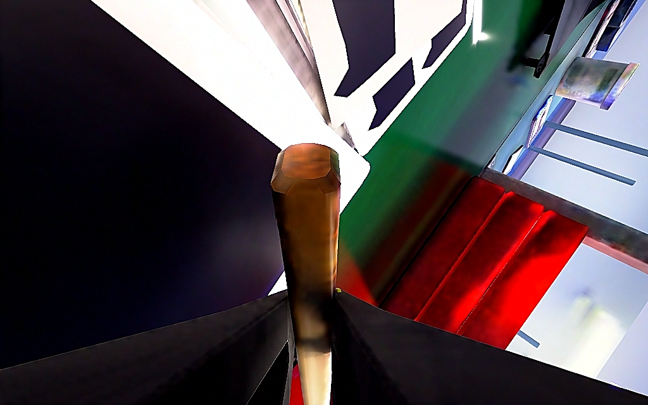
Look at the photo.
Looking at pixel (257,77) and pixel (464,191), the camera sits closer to pixel (257,77).
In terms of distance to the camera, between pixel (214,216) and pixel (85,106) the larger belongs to pixel (214,216).
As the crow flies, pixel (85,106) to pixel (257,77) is 0.042 metres.
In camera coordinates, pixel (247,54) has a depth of 0.078 metres.
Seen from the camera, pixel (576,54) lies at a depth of 0.712 metres.
